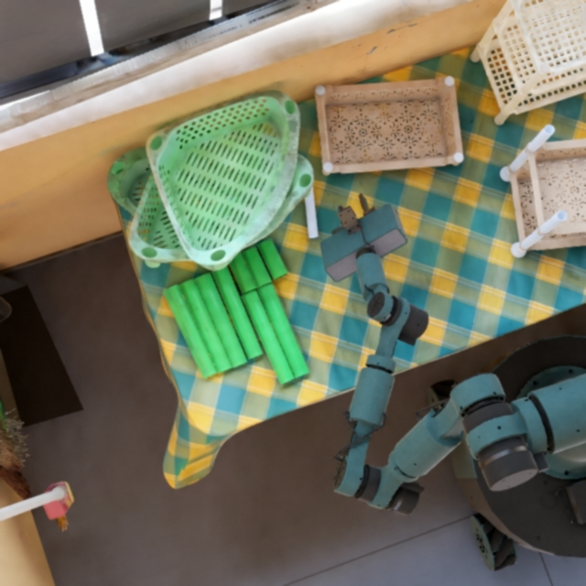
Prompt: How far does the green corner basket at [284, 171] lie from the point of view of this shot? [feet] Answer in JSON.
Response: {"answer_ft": 7.1}

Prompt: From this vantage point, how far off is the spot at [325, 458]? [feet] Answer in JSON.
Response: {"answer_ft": 9.5}

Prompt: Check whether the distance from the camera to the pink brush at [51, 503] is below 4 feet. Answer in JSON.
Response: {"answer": false}

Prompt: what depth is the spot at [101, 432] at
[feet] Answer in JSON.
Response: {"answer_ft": 9.4}

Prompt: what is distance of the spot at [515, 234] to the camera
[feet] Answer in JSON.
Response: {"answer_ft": 7.7}

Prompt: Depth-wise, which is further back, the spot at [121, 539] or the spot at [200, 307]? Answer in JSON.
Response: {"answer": "spot at [121, 539]"}

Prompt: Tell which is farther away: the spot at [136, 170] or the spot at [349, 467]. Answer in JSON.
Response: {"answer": "spot at [136, 170]"}

